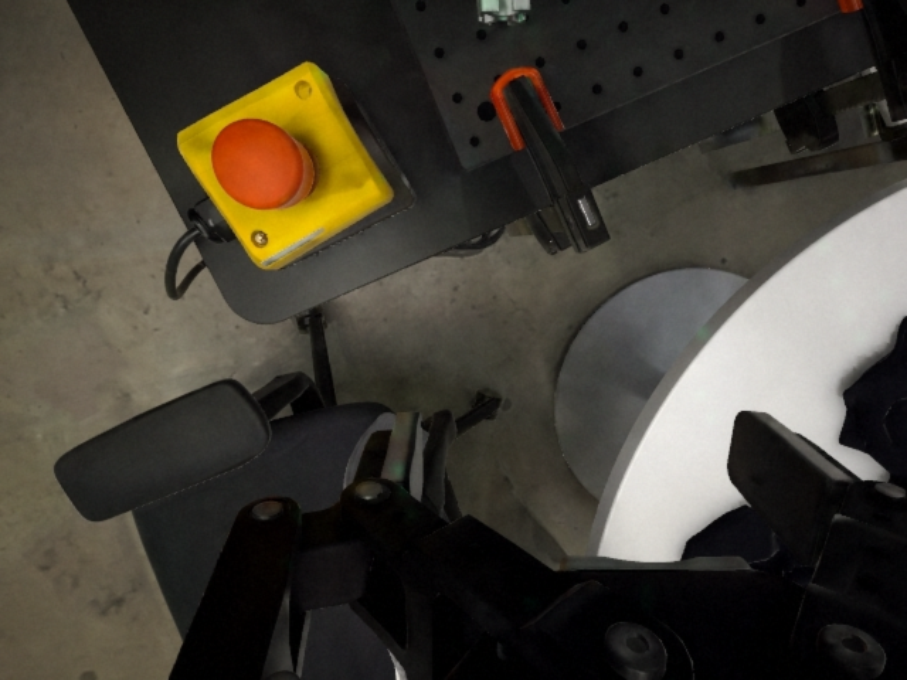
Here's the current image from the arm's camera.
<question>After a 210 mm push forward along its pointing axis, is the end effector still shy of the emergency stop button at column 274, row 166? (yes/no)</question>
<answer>No</answer>
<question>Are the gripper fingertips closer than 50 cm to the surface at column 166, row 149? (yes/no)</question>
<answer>Yes</answer>
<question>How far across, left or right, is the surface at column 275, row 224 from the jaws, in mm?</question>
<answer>Maybe 123 mm to the left.</answer>
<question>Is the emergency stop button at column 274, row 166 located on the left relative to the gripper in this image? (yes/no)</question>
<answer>Yes</answer>
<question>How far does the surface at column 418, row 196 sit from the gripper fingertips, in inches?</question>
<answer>Estimated at 8.2 in.</answer>
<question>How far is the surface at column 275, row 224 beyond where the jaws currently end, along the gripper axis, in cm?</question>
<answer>Approximately 13.2 cm.</answer>
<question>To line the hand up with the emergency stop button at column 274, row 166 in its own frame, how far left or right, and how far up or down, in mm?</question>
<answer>Shift 108 mm to the left and 73 mm up.</answer>
